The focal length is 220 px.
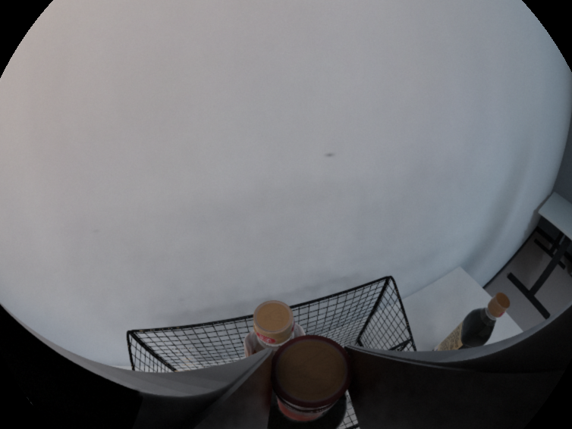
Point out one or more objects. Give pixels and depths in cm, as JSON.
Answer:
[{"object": "black wire rack", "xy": [378, 299], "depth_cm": 29.8}]

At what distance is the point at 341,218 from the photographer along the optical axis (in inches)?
10.55

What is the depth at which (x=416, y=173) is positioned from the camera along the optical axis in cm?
27.0

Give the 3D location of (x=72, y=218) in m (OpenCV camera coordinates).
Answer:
(-0.232, 0.004, 0.158)

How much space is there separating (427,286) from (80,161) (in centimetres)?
75.0

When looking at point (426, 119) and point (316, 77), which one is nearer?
point (316, 77)

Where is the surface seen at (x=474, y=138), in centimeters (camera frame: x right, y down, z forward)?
(34.1, -13.9, 27.7)

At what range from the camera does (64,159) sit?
0.129 meters

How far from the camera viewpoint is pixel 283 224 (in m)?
0.246

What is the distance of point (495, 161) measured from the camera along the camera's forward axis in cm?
34.3

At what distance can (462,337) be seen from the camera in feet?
0.778

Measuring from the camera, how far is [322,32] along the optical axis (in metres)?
0.148

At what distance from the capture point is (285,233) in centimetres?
25.3

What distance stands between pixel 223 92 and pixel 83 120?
0.133m

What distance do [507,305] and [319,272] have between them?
1.006 ft

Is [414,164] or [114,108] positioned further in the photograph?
[414,164]

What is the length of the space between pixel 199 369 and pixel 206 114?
179 mm

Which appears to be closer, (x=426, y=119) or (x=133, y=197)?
(x=133, y=197)
